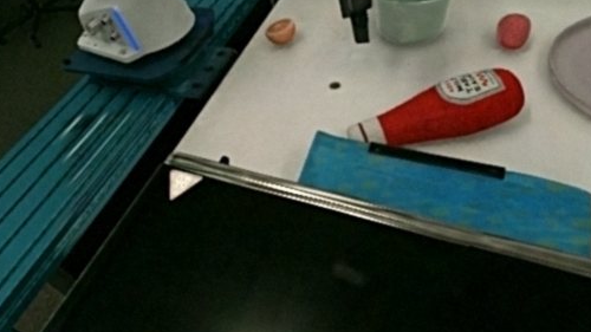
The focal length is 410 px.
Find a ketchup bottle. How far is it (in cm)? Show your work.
Position in the image: (459, 98)
Endpoints: (428, 88), (443, 139)
Apparent span = √((443 - 428)² + (139 - 88)²) = 53 px
Real span ≈ 6.7 cm
Depth = focal length × real span / apparent span = 410 × 6.7 / 53 = 51.8 cm
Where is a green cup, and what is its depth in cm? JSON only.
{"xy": [424, 10], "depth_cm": 63.4}
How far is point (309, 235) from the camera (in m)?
0.276
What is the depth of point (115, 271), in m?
0.290
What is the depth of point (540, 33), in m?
0.644
